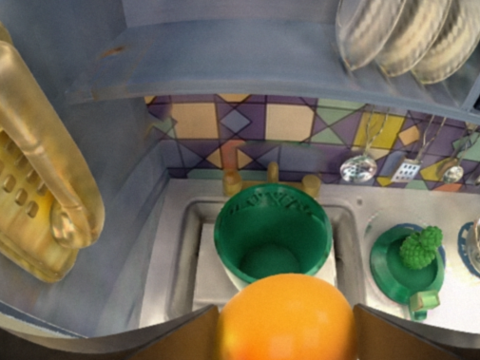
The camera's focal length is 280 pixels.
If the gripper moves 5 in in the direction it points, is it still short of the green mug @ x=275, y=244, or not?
yes
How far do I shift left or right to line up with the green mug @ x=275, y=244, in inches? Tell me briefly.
I'd say 0.3 in to the left.
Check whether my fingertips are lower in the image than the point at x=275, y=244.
Yes.
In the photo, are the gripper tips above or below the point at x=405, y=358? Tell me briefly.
The gripper tips appear above the point at x=405, y=358 in the photo.
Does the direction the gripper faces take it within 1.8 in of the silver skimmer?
no
